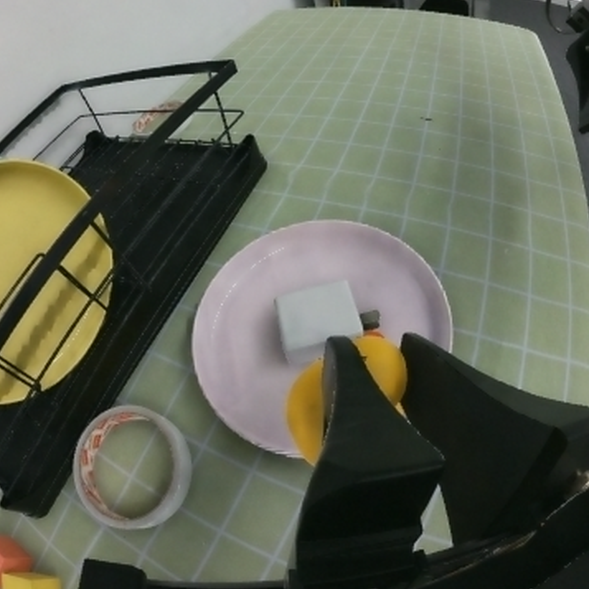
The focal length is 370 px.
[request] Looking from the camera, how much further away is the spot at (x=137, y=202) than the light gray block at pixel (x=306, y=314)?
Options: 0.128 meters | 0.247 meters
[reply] 0.128 meters
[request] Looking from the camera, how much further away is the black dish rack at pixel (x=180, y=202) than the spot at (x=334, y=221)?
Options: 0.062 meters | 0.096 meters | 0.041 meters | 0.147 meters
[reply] 0.062 meters
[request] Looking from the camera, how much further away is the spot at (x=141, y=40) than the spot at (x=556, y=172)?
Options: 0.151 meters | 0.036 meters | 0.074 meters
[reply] 0.151 meters
